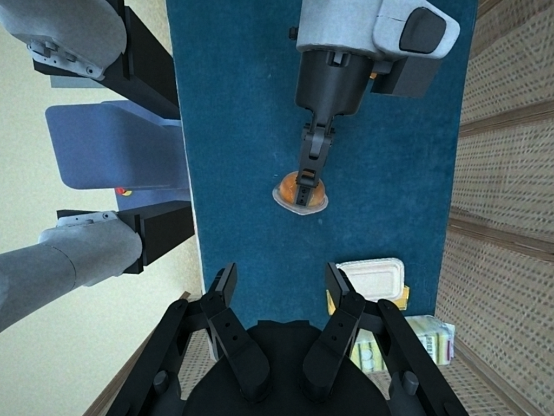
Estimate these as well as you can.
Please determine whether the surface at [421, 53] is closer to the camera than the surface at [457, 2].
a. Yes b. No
a.
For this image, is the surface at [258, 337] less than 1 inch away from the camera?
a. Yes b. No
b.
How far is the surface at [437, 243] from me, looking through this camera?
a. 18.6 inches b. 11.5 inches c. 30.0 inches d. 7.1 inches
a.
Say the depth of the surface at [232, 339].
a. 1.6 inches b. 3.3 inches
b.
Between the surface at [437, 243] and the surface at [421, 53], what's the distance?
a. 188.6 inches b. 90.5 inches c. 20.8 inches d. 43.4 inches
c.
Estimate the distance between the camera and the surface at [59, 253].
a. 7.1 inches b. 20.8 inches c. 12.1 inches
c.
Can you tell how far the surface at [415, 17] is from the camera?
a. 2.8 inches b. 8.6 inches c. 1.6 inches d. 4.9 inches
d.
